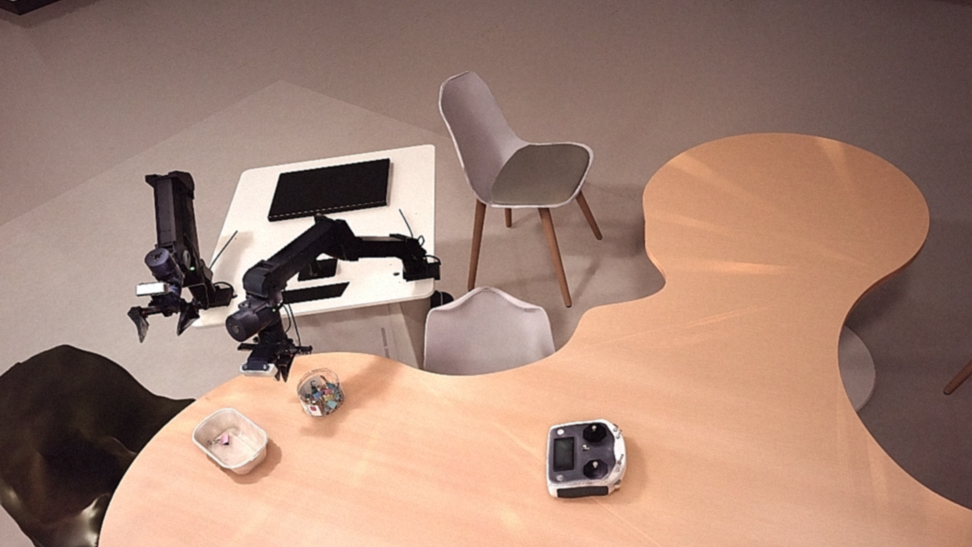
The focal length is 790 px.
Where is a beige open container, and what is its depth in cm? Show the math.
Pixel: (246, 437)
Edge pixels: (215, 460), (249, 419)
Span in pixels = sqrt((249 - 215)^2 + (460 - 419)^2) = 53 px
True span: about 11.8 cm
Depth = focal length * true span / span in pixels = 790 * 11.8 / 53 = 175.9 cm
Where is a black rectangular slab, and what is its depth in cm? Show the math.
Pixel: (320, 181)
Edge pixels: (273, 198), (389, 181)
Span in pixels = sqrt((389 - 273)^2 + (198 - 181)^2) = 117 px
True span: about 38.1 cm
Depth = focal length * true span / span in pixels = 790 * 38.1 / 117 = 257.3 cm
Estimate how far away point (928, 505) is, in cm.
152.5
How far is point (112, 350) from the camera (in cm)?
327.8
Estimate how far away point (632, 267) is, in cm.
333.8
